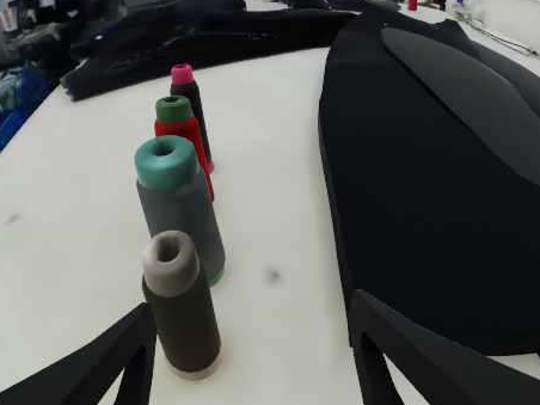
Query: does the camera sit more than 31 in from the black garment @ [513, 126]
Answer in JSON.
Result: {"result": false}
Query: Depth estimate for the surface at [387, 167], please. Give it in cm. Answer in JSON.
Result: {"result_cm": 30.2}
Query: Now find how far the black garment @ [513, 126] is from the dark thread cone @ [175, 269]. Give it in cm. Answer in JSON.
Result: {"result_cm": 43.3}
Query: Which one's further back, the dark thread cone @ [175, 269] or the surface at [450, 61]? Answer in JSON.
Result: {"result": "surface at [450, 61]"}
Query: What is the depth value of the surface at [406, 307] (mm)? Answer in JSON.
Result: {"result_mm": 192}
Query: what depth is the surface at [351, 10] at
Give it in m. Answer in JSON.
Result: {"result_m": 1.304}
